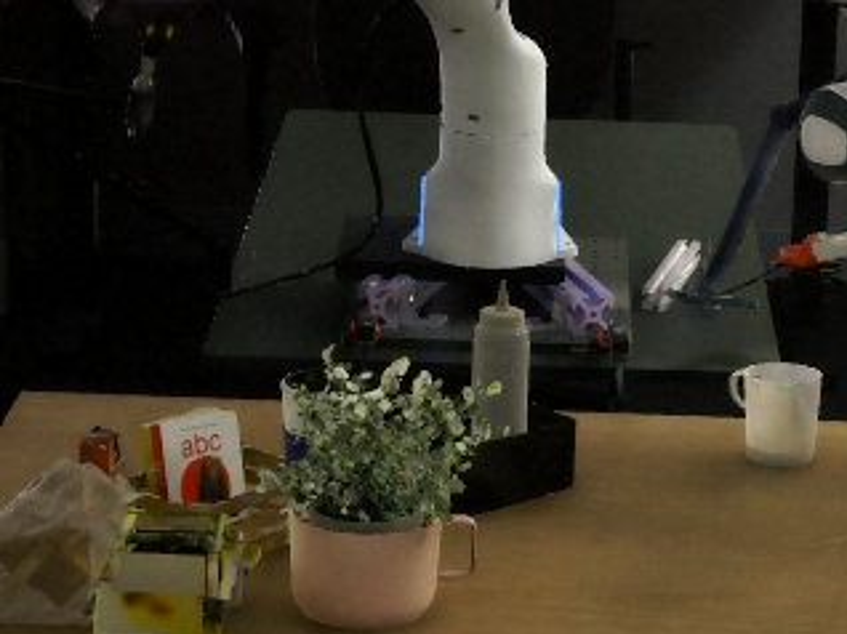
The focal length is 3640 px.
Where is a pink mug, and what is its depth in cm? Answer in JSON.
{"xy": [390, 563], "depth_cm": 297.3}
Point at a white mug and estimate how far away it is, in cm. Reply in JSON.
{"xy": [792, 422], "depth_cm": 346.2}
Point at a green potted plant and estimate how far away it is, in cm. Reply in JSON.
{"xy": [371, 512], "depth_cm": 299.4}
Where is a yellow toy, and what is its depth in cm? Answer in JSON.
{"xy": [193, 563], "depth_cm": 285.6}
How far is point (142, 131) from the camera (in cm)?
357.1
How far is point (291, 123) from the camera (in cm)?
480.3
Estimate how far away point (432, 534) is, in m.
3.000
